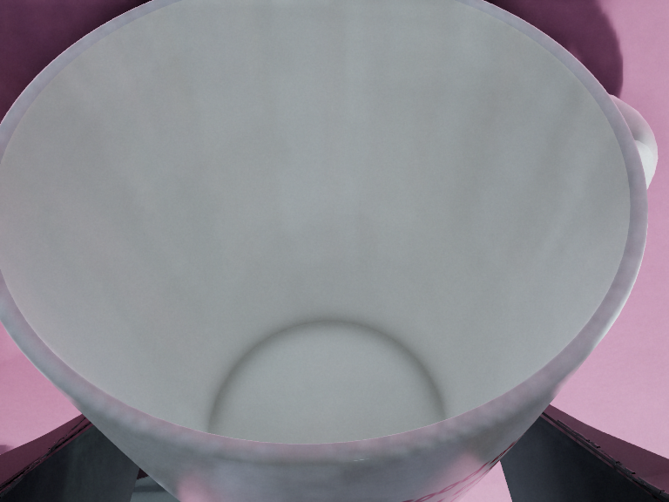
Which is nearer to us in this shot, pixel 142,94 or pixel 619,375? -> I'd say pixel 142,94.
Please determine whether pixel 569,251 is closer to the camera than pixel 624,78. Answer yes or no. -> Yes
Checking: how far is pixel 173,318 from my camera right now? -> It's 13.1 cm away.
